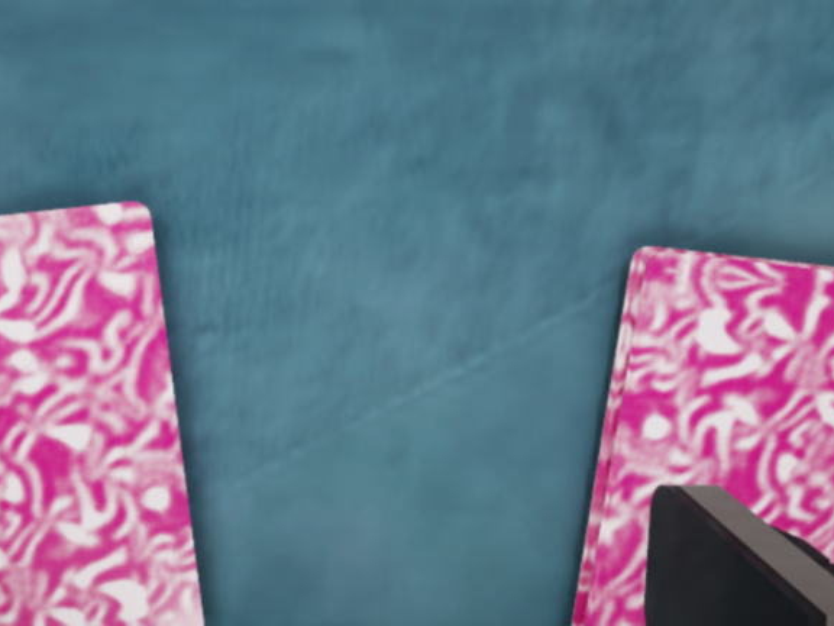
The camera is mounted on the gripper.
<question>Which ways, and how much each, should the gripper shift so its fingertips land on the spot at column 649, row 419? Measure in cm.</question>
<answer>Right 6.3 centimeters, up 0.2 centimeters, forward 4.9 centimeters</answer>
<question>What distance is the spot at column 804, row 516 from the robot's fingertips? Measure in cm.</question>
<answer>~10.8 centimeters</answer>
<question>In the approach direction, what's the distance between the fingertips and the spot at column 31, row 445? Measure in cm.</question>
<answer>~4.7 centimeters</answer>
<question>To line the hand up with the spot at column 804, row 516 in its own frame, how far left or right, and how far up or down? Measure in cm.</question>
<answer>Right 9.4 centimeters, down 1.7 centimeters</answer>
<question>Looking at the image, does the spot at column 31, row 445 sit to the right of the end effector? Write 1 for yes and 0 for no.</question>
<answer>0</answer>
